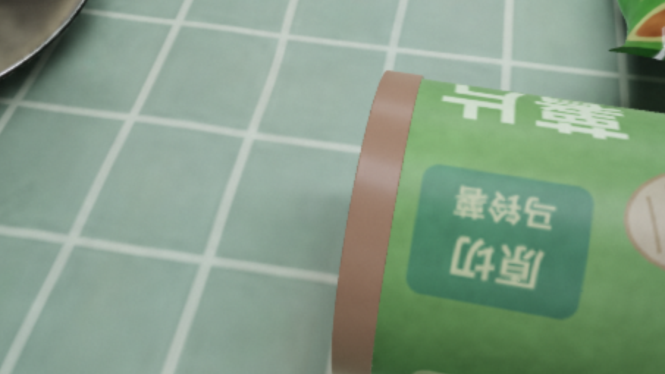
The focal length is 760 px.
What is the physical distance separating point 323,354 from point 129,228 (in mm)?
67

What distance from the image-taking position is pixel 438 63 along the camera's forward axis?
25.5 centimetres

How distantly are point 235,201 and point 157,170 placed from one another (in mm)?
27

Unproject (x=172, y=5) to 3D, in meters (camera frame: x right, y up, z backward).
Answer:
(-0.058, 0.066, -0.274)

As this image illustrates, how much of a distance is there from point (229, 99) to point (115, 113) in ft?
0.12

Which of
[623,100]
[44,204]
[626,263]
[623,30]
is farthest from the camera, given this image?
[623,30]

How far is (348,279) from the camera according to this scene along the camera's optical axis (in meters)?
0.14

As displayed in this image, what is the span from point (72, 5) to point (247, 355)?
0.477ft

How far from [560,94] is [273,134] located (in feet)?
0.31

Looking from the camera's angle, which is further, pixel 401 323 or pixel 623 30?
pixel 623 30

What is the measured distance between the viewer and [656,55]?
0.22 m

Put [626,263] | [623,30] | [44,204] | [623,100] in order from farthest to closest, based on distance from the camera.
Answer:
[623,30] > [623,100] > [44,204] > [626,263]

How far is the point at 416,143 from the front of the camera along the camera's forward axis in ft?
0.46

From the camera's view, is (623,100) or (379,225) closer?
(379,225)

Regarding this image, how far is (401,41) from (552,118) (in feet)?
0.41

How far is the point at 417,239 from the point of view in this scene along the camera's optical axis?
0.439ft

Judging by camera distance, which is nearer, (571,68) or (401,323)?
(401,323)

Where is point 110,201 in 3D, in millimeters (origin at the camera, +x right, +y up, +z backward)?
(-64, -4, -217)

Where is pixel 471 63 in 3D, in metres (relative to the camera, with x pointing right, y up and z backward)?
(0.047, 0.042, -0.255)

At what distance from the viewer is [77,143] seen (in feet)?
0.76

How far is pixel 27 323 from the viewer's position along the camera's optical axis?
19.2 cm

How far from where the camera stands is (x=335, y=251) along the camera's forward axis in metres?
0.21

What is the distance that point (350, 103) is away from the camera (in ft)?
0.80
